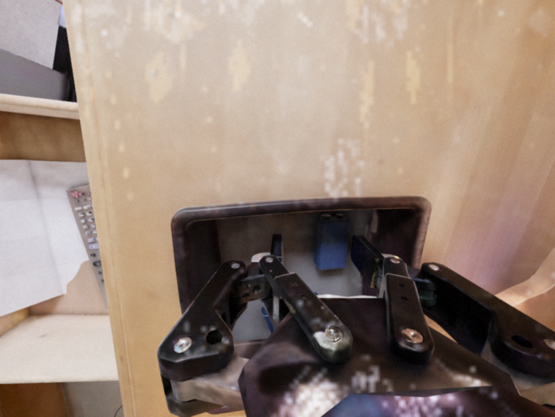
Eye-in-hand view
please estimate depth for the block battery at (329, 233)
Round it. The camera sees the block battery at (329, 233) at a depth of 17 cm.
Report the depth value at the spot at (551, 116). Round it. The range from the camera to the spot at (551, 116) is 19 cm.
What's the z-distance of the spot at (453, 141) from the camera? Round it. The z-distance from the camera to the spot at (453, 141) is 18 cm.
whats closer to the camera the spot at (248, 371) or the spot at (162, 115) Out of the spot at (248, 371) and the spot at (162, 115), closest to the camera is the spot at (248, 371).
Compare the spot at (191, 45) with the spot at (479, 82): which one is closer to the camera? Comparing the spot at (191, 45) and the spot at (479, 82), the smaller distance from the camera belongs to the spot at (191, 45).
